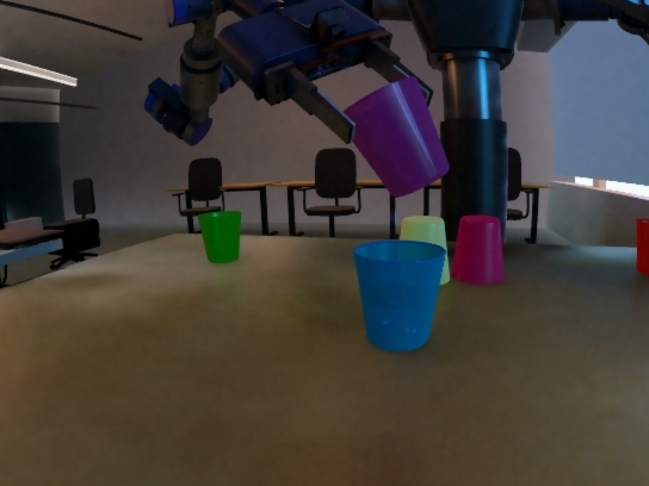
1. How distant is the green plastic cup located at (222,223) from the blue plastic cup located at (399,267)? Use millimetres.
395
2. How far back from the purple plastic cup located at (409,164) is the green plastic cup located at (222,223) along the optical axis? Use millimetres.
314
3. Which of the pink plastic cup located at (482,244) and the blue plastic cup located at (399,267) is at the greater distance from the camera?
pink plastic cup
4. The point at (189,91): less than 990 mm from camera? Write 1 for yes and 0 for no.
1
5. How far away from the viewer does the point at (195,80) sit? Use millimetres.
500
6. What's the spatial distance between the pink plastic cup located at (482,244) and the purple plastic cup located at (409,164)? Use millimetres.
230
